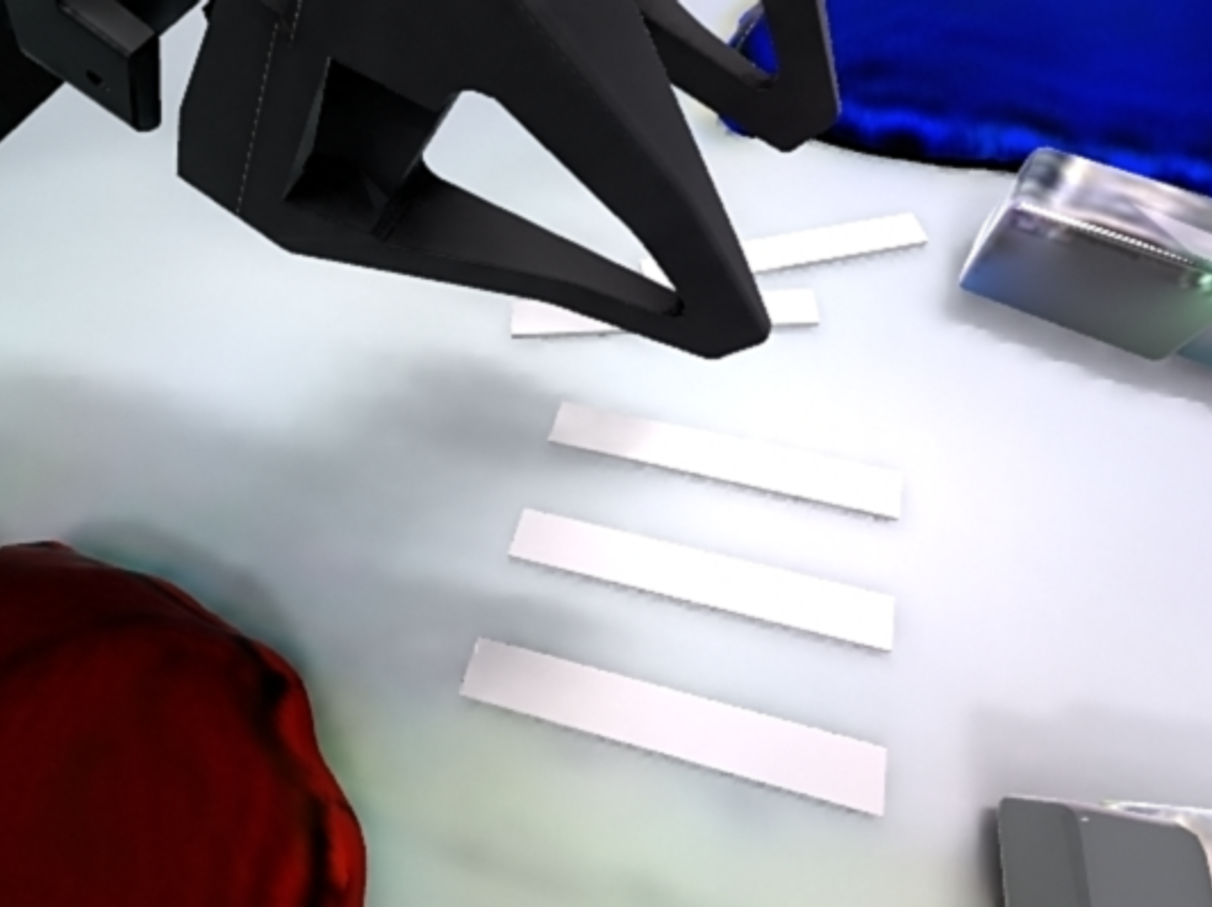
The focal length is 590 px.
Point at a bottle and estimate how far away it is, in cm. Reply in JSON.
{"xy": [1076, 262], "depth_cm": 19.2}
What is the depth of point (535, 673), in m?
0.16
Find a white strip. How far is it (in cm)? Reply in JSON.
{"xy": [503, 667], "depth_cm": 16.3}
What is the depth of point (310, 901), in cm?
12.6
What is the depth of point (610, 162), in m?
0.07
